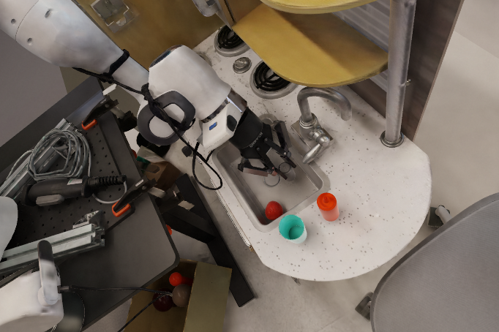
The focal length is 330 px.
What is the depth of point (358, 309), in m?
0.998
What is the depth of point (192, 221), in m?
1.114
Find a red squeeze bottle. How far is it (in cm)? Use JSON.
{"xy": [324, 203], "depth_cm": 57.6}
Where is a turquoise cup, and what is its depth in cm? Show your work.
Location: (293, 228)
Endpoints: (292, 214), (292, 242)
Size in pixels = 242 - 214 = 28 px
Actual size: about 5.2 cm
Distance = focal length * actual size / size in pixels = 330 * 5.2 / 28 = 61.3 cm
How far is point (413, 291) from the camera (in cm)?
61.8
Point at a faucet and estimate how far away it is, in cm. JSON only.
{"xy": [342, 104], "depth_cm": 55.1}
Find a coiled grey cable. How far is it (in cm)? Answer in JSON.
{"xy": [42, 142], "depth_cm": 76.1}
